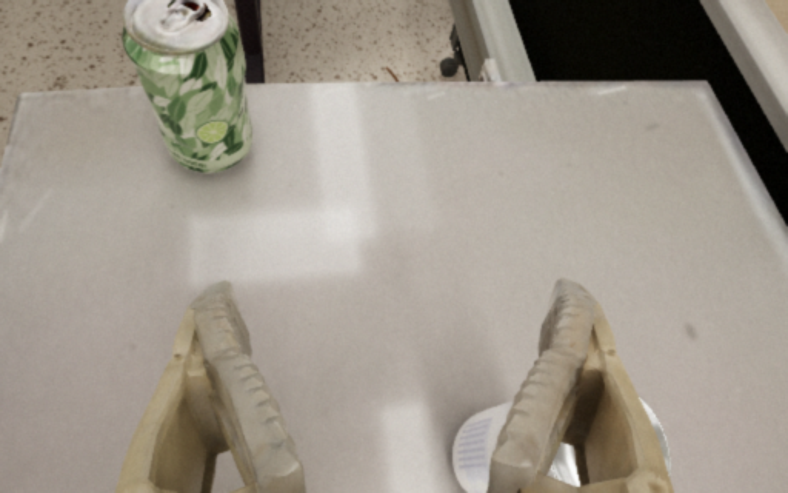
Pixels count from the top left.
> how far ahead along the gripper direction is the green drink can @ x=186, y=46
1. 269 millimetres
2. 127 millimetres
2. 127 millimetres
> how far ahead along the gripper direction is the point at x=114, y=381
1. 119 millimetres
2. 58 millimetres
2. 58 millimetres
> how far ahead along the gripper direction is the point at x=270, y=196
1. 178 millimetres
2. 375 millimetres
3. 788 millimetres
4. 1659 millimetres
1. 178 millimetres
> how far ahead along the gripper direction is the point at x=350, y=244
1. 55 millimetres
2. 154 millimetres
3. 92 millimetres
2. 154 millimetres
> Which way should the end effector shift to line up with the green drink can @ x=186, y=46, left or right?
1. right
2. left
2. left
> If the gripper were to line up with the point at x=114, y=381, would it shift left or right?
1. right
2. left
2. left
